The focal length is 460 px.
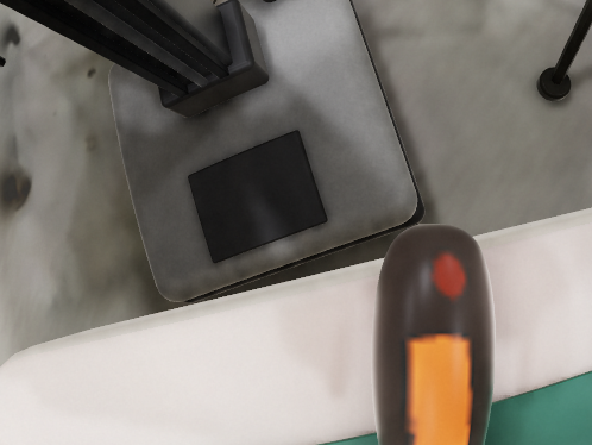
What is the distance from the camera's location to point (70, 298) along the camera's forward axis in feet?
3.459

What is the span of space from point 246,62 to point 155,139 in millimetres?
231

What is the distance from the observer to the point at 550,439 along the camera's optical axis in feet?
0.350

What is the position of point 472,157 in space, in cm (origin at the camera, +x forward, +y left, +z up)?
(81.4, -32.7, 12.6)

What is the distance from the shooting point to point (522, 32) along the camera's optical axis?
2.587 feet

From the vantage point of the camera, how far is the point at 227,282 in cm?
75.6

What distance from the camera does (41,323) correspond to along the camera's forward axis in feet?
3.564

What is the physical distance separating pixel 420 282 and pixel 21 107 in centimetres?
134.3

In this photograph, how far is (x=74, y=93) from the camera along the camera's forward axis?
106.1 centimetres

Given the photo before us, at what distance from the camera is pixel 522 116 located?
78.9 cm

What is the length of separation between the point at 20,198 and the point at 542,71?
4.181ft

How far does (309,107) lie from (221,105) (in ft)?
0.490

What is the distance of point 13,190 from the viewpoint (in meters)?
1.116

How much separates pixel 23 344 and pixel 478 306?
1337 millimetres

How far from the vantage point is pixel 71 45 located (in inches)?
42.23

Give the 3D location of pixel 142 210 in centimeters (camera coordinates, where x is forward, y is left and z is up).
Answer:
(77.6, 26.9, 2.4)

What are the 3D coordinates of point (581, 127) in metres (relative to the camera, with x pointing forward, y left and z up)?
(0.756, -0.542, 0.195)
